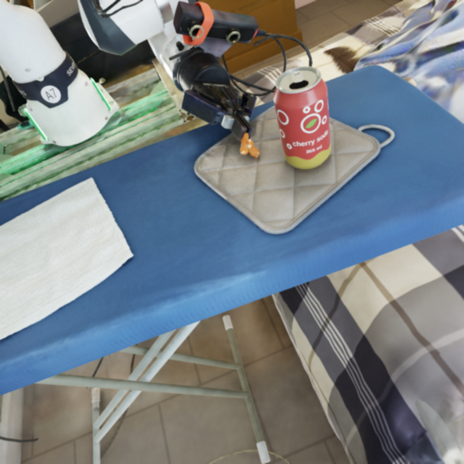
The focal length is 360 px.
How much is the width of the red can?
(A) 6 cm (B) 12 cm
(A) 6 cm
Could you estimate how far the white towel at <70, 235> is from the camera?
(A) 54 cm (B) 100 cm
(A) 54 cm
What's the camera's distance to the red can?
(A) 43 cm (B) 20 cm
(A) 43 cm
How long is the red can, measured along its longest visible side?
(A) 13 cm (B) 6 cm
(A) 13 cm
